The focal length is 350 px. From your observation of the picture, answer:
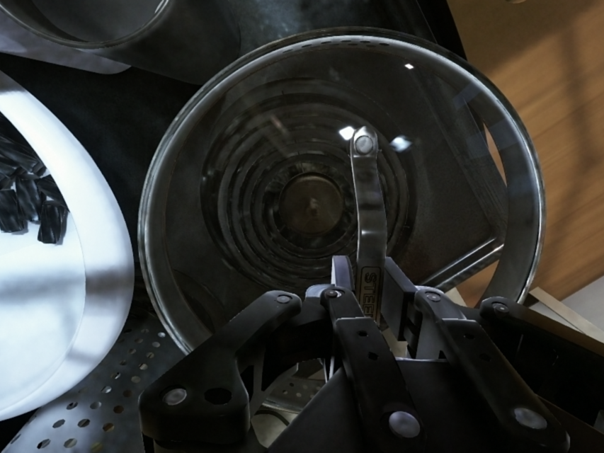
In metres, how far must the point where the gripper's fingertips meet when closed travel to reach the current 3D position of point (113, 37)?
0.21

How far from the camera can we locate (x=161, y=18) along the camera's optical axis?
0.448ft

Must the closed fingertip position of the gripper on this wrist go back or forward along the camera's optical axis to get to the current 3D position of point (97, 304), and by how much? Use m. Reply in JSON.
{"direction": "forward", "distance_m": 0.063}

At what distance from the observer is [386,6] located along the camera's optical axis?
0.30 meters

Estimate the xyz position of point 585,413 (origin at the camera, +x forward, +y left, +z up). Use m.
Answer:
(0.098, -0.082, -0.054)

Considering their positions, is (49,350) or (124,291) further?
(49,350)

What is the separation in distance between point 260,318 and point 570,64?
154.4 cm

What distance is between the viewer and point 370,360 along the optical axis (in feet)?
0.27

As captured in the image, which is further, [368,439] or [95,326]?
[95,326]

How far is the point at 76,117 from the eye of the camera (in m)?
0.32

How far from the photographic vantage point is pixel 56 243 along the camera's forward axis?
13.99 inches

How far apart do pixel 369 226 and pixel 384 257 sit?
15mm

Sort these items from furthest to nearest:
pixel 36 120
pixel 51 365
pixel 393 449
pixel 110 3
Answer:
pixel 51 365
pixel 110 3
pixel 36 120
pixel 393 449

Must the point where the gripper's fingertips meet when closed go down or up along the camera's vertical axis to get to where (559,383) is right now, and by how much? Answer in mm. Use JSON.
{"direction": "down", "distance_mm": 22}

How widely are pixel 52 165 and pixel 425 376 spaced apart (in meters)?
0.22

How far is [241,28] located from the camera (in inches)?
12.08

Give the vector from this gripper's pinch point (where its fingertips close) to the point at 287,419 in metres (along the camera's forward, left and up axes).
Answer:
(0.324, 0.048, -0.246)

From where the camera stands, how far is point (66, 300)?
340 millimetres

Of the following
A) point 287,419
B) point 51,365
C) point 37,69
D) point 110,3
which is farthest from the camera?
point 287,419

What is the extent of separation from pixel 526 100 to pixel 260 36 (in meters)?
1.25

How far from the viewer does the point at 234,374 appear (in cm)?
8.3

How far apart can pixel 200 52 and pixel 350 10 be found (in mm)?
169

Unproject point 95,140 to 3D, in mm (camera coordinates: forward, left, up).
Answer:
(330, 187, 79)

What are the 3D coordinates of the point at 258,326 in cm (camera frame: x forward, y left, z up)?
(9.7, 1.2, -2.8)

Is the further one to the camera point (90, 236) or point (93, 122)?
point (93, 122)

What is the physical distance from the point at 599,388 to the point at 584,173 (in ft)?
5.18

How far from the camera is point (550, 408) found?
0.258ft
